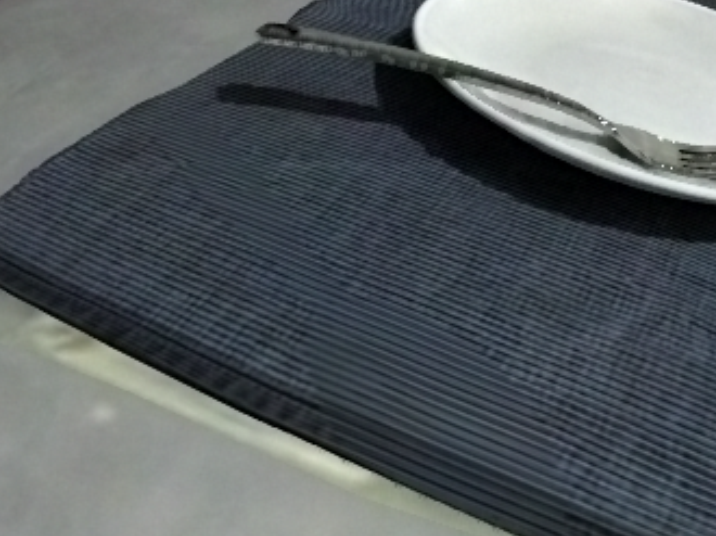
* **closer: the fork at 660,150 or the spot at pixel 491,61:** the fork at 660,150
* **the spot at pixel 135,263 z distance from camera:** 22.1 centimetres
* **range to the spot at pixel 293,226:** 23.7 centimetres
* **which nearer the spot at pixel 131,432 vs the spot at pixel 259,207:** the spot at pixel 131,432
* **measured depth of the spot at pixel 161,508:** 16.2 centimetres
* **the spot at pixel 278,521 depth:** 16.1 centimetres
